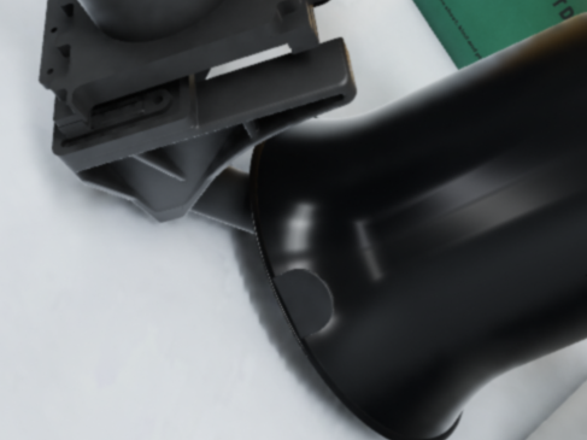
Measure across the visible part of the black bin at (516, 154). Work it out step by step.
Real size ≈ 12.7 cm
Opposite edges: (431, 81), (539, 357)
Size in pixels = √((539 − 431)² + (357 − 81)²) = 296 px
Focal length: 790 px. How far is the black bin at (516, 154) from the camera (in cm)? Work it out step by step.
Depth = focal length × real size ÷ size in pixels = 790 × 12.7 ÷ 296 = 33.9 cm
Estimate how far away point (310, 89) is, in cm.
24.4
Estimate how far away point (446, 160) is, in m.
0.325
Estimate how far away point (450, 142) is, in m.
0.328
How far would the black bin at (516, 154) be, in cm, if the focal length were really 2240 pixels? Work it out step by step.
Depth = focal length × real size ÷ size in pixels = 2240 × 12.7 ÷ 296 = 96.1 cm
